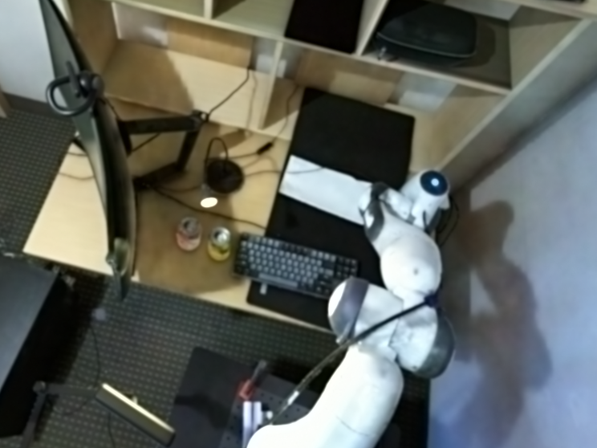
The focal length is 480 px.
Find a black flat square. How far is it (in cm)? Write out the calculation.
Location: (313, 11)
Endpoints: (291, 7), (359, 24)
Size in the image = √((359 − 291)² + (24 − 7)²) = 70 px
Actual size ≈ 18.1 cm
Depth = focal length × actual size / size in the image = 480 × 18.1 / 70 = 124.1 cm
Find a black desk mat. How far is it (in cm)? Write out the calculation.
Location: (372, 142)
Endpoints: (293, 129), (410, 158)
Size in the image = √((410 − 293)² + (158 − 129)²) = 121 px
Actual size ≈ 40.3 cm
Depth = focal length × actual size / size in the image = 480 × 40.3 / 121 = 159.9 cm
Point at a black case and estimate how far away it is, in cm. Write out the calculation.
Location: (412, 30)
Endpoints: (423, 63), (429, 0)
Size in the image = √((429 − 423)² + (63 − 0)²) = 63 px
Actual size ≈ 14.9 cm
Depth = focal length × actual size / size in the image = 480 × 14.9 / 63 = 113.5 cm
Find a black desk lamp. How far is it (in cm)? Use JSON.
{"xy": [213, 169], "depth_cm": 156.8}
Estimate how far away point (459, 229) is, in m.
2.10
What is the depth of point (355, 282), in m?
0.87
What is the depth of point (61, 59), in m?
1.29
